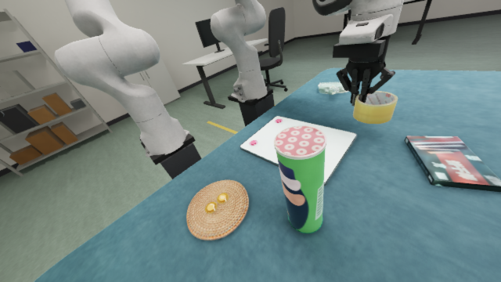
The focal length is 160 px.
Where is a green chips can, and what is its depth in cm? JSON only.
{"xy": [300, 207], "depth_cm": 26.8}
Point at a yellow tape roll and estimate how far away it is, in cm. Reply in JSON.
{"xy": [370, 111], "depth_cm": 41.8}
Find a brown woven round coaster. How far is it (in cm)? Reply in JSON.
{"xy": [221, 224], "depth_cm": 36.3}
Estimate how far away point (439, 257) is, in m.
0.253
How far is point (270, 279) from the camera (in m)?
0.276
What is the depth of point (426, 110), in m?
0.521
